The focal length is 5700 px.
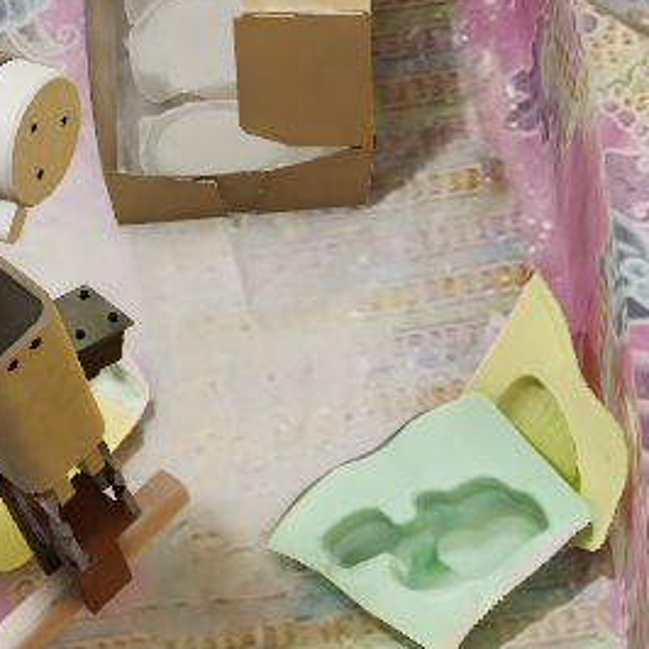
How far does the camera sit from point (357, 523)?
223.3cm

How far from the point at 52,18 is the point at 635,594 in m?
0.377

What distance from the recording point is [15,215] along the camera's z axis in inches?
72.62

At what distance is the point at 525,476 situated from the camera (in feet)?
7.251

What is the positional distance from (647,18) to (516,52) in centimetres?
11.6

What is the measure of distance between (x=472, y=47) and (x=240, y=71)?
0.162 m

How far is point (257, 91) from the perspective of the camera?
2242 millimetres

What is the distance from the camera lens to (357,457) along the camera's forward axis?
2243 mm

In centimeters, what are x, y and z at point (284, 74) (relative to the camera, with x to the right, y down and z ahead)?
(-1.6, -9.8, 223.2)

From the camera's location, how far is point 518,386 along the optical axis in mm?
2232

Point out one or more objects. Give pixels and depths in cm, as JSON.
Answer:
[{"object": "green silicone mold", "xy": [369, 530], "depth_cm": 223.7}]

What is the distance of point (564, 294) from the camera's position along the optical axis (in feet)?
7.530

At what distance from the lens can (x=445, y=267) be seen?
230.6 cm

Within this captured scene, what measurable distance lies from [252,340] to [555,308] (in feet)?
0.478

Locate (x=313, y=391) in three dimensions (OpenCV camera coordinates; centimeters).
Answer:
(-0.4, 2.7, 228.1)
